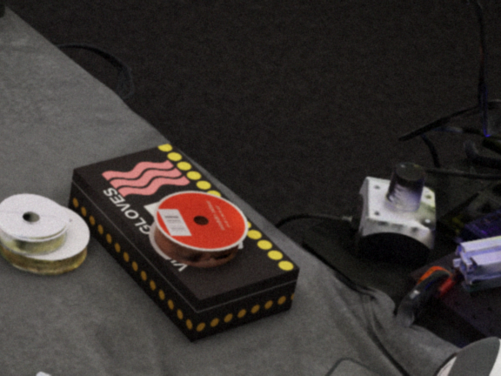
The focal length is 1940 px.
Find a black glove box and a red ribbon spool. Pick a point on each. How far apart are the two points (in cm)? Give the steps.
Black glove box: at (229, 288), depth ≈ 198.2 cm
Red ribbon spool: at (192, 237), depth ≈ 199.6 cm
Gap across the image ≈ 6.4 cm
Depth gap = 199.6 - 198.2 = 1.4 cm
Total distance = √(gap across the image² + depth gap²) = √(6.4² + 1.4²) = 6.6 cm
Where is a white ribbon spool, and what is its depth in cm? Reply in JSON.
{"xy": [24, 213], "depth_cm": 205.2}
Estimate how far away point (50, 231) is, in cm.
202.8
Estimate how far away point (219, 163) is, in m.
3.496
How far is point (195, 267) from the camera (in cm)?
200.0
